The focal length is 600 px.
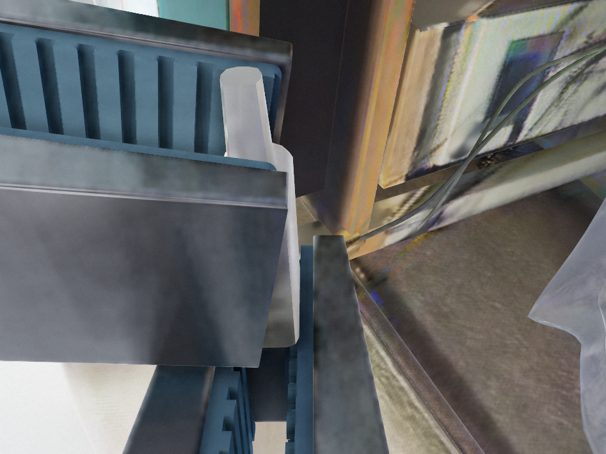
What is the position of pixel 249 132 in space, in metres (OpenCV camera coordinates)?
(-0.005, -0.010, 0.061)

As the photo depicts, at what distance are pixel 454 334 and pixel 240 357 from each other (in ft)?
2.423

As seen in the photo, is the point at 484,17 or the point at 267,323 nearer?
the point at 267,323

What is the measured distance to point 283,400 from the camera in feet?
0.276

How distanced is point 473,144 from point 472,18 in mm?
164

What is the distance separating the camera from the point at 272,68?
6.9 centimetres

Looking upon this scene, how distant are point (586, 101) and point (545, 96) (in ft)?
0.290

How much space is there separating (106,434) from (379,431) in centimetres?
136.6

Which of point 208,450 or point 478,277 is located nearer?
point 208,450

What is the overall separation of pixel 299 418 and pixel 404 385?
0.657m

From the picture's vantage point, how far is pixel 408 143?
61.7cm

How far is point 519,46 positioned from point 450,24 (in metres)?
0.109

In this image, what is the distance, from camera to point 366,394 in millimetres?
68

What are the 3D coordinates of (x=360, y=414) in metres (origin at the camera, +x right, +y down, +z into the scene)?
(0.006, 0.020, 0.065)

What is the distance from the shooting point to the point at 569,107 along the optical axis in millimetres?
728

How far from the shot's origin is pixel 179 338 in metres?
0.061

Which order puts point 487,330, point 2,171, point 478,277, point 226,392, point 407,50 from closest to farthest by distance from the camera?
point 2,171 → point 226,392 → point 407,50 → point 487,330 → point 478,277

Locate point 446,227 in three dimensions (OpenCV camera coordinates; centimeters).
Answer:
(21.3, 0.0, 88.9)

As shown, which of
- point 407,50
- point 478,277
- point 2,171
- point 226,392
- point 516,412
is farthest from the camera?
point 478,277

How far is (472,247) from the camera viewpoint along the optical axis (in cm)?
86.6

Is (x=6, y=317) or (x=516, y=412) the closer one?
(x=6, y=317)

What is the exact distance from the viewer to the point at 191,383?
6.9cm

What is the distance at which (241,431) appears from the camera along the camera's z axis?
75 mm
